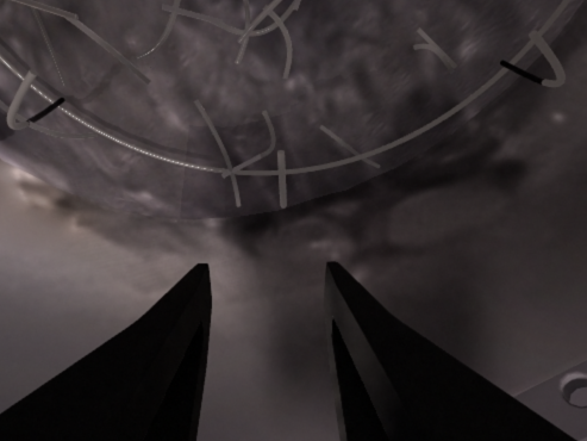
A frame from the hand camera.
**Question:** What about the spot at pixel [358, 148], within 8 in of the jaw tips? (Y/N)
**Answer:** Y.

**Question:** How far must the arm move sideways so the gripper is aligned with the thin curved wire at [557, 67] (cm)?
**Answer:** 7.9 cm to the right.

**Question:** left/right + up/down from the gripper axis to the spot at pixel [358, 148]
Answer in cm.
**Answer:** 4.5 cm to the right and 1.0 cm down.

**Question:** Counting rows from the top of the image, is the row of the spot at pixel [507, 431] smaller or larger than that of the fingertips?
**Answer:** Larger.

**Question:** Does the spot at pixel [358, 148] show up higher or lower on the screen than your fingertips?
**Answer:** Higher.

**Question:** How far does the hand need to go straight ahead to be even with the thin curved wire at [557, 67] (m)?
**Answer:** Roughly 0.026 m.

